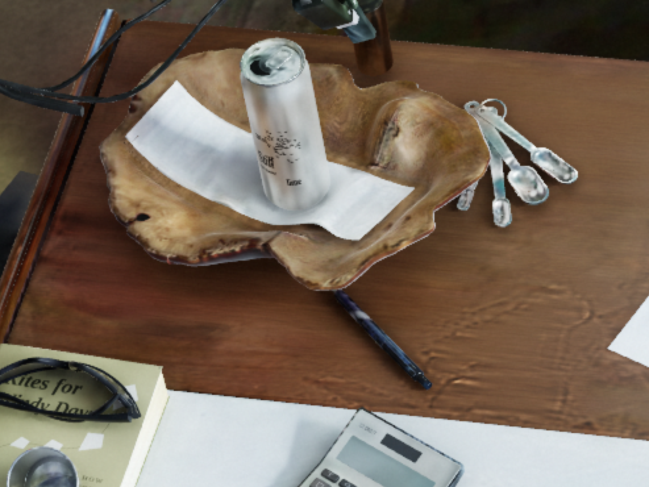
1. What's the depth of the black glasses at (23, 369) in this frame, in m?
2.66m.
2. What is the distance between the camera and the point at (283, 75), in m?
2.67m.
3. Find the distance between the small dark cylinder at (371, 51) and the camera. (Unit: m)
2.84m.
4. So how far away from us is the white paper strip at (169, 144) in this picture, in m?
2.82m.
5. depth from camera for the point at (632, 175)
(Unit: m)
2.77m.
6. For this image, determine the depth of the point at (70, 481). (Unit: m)
2.58m.
7. Judging from the image, how far is the black glasses at (23, 369) from the small dark cylinder at (371, 51), in m?
0.42m.
